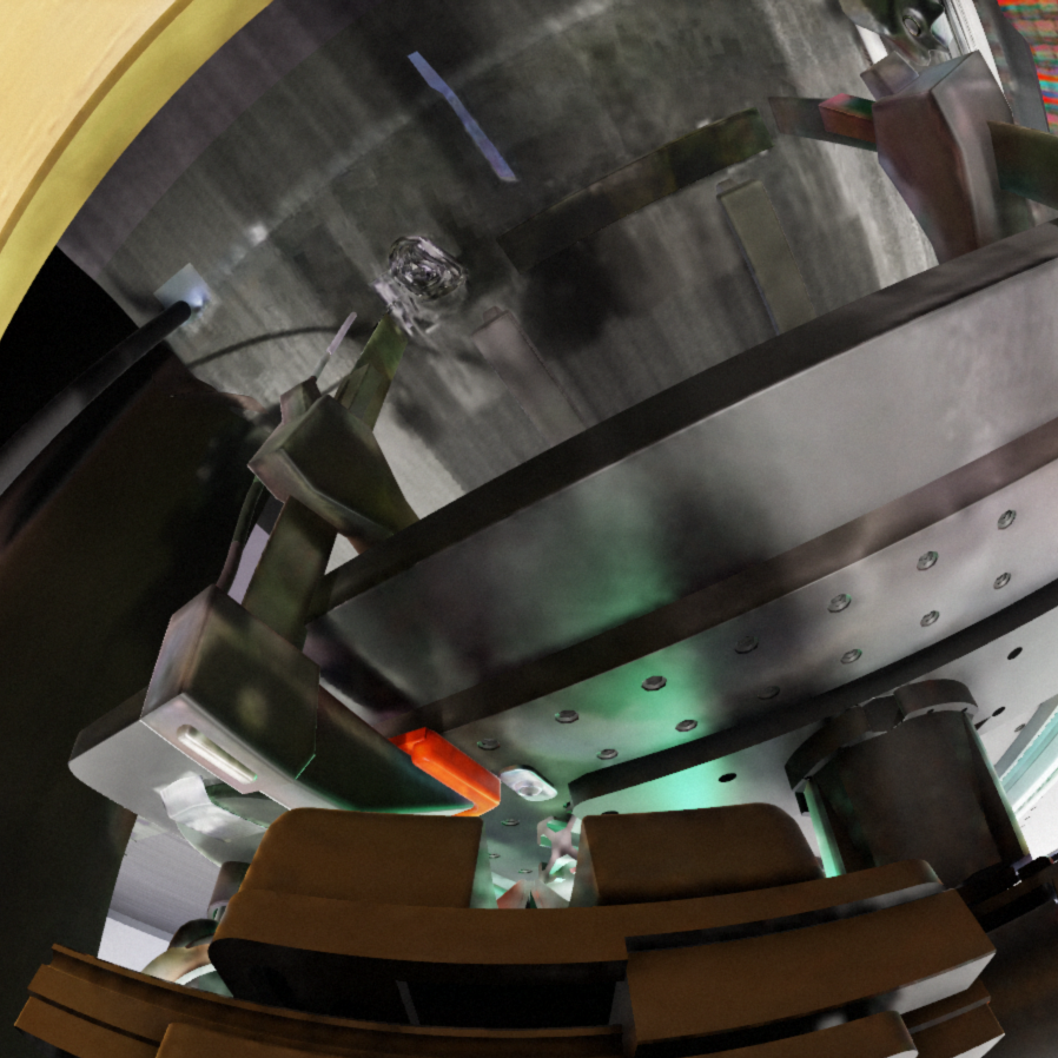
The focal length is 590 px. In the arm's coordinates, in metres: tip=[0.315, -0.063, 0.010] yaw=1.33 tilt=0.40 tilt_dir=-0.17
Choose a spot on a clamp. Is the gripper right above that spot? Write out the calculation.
Clamp: pixel (953, 141)
Spot straight below the gripper: (523, 775)
Offset right in the picture ≈ 0.115 m
Offset up in the picture ≈ 0.181 m
Picture right, in the arm's axes = (cos(yaw), sin(yaw)) = (cos(1.33), sin(1.33)) = (0.238, 0.971)
Picture up, in the arm's axes = (-sin(yaw), cos(yaw)) = (-0.971, 0.238)
Move = offset right * picture right + offset up * picture up = 0.115 * (0.238, 0.971) + 0.181 * (-0.971, 0.238) = (-0.148, 0.155) m
New position = tip + move = (0.315, -0.063) + (-0.148, 0.155) = (0.167, 0.092) m
Length of the move = sqrt((-0.148)^2 + 0.155^2) = 0.214 m
Lined up (within 0.02 m)? 0.214 >= 0.02, so no
